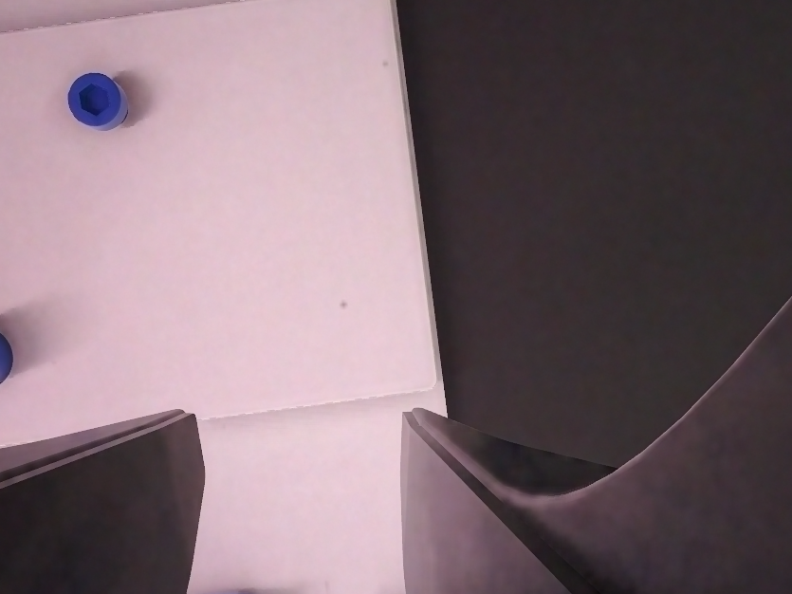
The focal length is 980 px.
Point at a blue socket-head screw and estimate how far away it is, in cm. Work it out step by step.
Pixel: (100, 93)
Edges: (79, 121), (116, 83)
Size in the image = √((116 - 79)² + (121 - 83)²) = 53 px
True size ≈ 1.3 cm
Distance from the camera = focal length × true size / size in the image = 980 × 1.3 / 53 = 24.0 cm
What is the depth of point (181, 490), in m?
0.10
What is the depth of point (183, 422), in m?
0.11
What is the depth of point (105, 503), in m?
0.08
